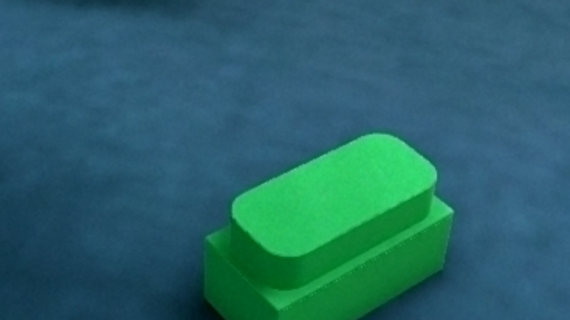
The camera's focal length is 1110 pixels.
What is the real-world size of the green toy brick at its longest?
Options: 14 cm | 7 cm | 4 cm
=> 7 cm
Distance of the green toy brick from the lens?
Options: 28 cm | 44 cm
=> 28 cm
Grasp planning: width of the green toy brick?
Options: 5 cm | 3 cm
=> 5 cm
